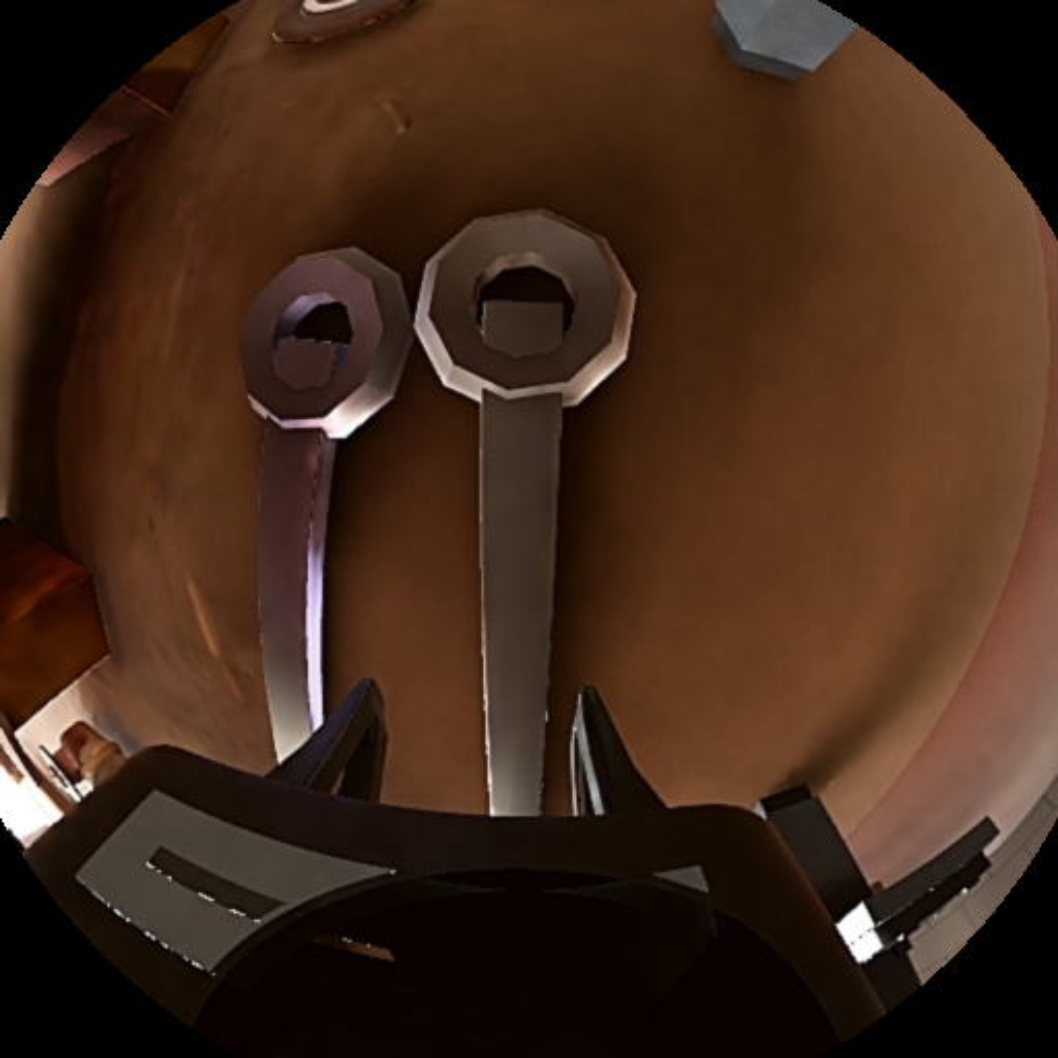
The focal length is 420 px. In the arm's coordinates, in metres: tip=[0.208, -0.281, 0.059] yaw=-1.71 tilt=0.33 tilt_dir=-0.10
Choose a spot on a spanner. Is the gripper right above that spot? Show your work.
Spanner: at (550, 366)
Where the gripper would land: (484, 644)
Error right in the image ≈ 0.023 m
Error up in the image ≈ 0.095 m
Image right, in the arm's axes = (cos(yaw), sin(yaw)) = (cos(-1.71), sin(-1.71)) = (-0.139, -0.990)
Image up, in the arm's axes = (-sin(yaw), cos(yaw)) = (0.990, -0.139)
Move = error right × image right + error up × image up = 0.023 × (-0.139, -0.990) + 0.095 × (0.990, -0.139) = (0.091, -0.036) m
Target = tip + move = (0.208, -0.281) + (0.091, -0.036) = (0.299, -0.317) m
Length of the move = √(0.091² + (-0.036)²) = 0.098 m
Lined up (within 0.02 m)? 0.098 ≥ 0.02, so no
